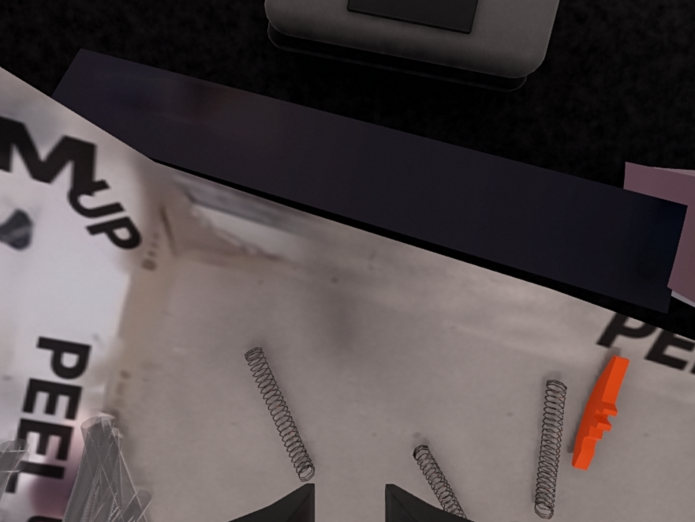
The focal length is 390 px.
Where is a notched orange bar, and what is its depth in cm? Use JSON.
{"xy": [605, 384], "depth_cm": 14.8}
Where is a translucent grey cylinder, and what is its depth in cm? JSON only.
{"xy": [113, 520], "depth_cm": 14.9}
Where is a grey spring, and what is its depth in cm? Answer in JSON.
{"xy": [538, 503], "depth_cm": 16.2}
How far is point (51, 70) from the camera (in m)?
0.826
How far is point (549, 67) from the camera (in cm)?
81.2
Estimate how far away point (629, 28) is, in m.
0.796
